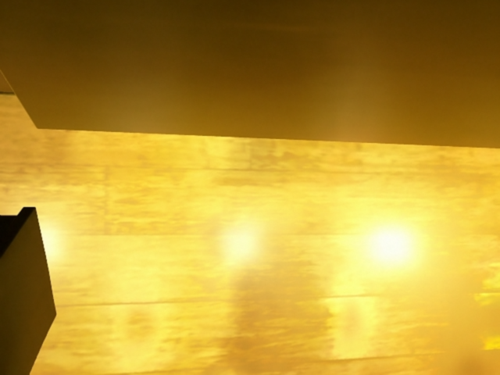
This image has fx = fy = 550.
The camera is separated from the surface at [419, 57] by 10.0 centimetres.
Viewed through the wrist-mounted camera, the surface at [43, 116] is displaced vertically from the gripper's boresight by 0.4 centimetres up.
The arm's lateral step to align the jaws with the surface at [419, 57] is 2.2 centimetres right.
